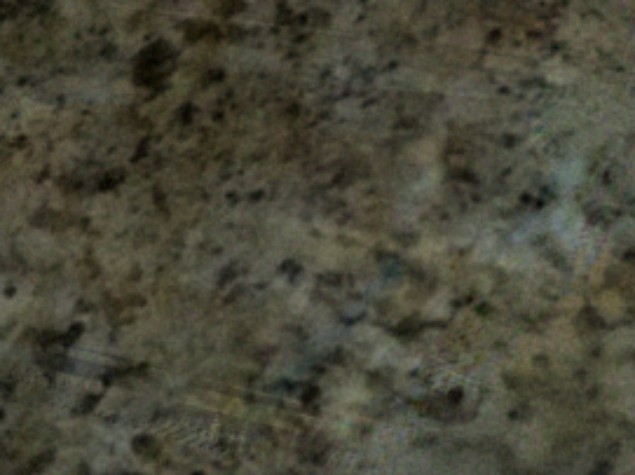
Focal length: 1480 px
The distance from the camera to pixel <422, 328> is 11.9 in.
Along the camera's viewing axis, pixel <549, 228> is 12.1 in out.
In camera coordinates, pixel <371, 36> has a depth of 13.7 in.
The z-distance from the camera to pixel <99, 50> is 14.5 in.
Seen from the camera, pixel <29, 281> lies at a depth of 13.2 in.
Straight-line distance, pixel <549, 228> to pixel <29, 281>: 4.6 in.
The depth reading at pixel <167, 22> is 14.4 in.
